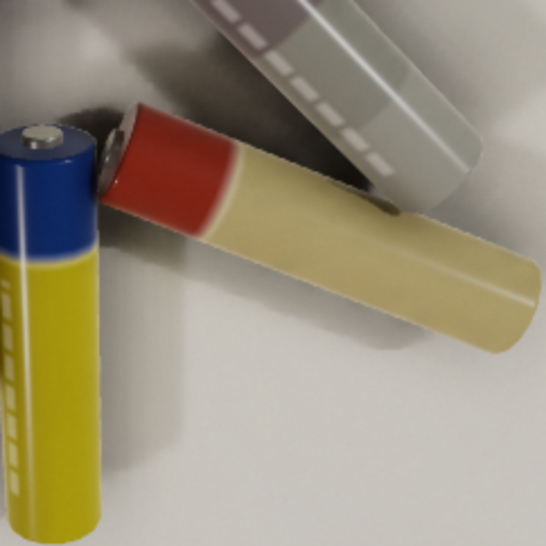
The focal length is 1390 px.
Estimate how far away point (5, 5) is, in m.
0.13
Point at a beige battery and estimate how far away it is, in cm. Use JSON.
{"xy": [483, 292], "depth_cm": 13.3}
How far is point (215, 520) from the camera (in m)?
0.16
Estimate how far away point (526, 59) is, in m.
0.13
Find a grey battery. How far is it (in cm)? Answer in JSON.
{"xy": [398, 104], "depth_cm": 12.5}
